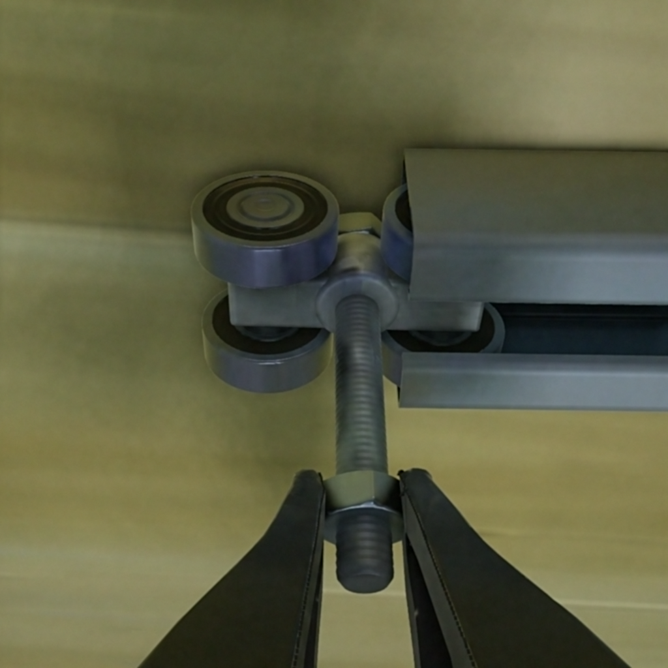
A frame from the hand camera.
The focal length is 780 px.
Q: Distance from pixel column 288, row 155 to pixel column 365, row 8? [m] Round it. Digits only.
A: 0.04
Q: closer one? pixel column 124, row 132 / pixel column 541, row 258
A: pixel column 541, row 258
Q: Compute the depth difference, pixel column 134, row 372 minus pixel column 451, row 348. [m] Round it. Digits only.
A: 0.05
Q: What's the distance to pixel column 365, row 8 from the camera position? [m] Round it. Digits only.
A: 0.18
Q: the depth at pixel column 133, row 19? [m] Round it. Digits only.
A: 0.18
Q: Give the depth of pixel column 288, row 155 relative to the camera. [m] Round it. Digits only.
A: 0.20
